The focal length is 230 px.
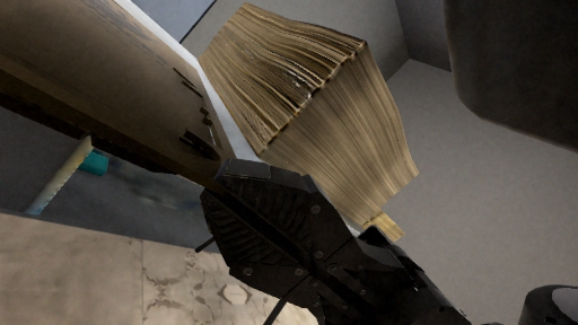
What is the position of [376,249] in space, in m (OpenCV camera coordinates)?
(0.057, 0.057, 0.151)

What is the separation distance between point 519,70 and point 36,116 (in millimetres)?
184

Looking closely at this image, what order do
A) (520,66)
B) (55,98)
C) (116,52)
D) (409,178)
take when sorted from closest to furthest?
(55,98) < (520,66) < (116,52) < (409,178)

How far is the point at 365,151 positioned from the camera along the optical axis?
0.425 meters

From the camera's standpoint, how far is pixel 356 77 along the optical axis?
0.316 metres

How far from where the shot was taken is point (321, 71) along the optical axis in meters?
0.311

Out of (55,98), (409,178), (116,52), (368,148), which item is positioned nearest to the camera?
(55,98)

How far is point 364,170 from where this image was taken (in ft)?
1.508

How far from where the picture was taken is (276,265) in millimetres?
125

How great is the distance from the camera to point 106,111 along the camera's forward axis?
0.086 metres

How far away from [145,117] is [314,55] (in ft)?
0.887

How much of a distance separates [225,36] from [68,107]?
0.627 metres

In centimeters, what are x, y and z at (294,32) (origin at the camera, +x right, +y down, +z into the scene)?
(0.9, -22.8, 40.5)

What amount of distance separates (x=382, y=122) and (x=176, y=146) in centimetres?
35.3

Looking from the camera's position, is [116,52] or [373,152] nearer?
[116,52]

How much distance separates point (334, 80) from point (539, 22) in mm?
234

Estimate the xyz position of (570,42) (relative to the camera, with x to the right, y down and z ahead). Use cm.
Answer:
(9.3, -4.0, 7.6)

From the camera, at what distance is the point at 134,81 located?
15.6cm

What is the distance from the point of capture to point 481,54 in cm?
10.4

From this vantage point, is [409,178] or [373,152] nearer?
[373,152]

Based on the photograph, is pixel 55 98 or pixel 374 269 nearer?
pixel 55 98

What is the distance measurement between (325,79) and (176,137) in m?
0.218

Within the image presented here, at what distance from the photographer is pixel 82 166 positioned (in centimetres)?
101.5
